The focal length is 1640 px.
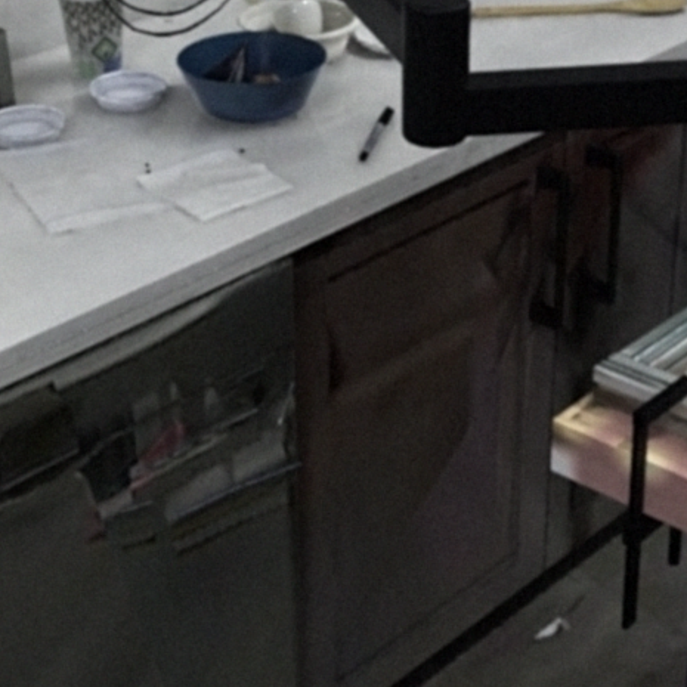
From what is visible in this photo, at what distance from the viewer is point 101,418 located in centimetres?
158.7

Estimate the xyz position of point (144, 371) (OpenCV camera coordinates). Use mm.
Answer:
(-194, 27, 1607)

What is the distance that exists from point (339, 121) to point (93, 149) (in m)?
0.285

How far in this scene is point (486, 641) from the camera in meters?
2.408

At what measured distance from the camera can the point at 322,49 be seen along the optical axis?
192.1 cm

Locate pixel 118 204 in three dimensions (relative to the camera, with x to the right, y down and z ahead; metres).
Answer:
(-0.234, -0.145, 1.711)

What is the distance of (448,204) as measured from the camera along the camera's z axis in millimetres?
1904

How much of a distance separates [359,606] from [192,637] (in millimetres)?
321

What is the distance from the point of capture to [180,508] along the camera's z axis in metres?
1.723

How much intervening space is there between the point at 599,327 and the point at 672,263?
175 millimetres

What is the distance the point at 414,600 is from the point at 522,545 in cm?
21.5

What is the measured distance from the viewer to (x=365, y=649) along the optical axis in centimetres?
211.9

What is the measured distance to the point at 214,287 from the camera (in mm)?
1633

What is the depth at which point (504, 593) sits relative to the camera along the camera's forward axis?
2.312 meters
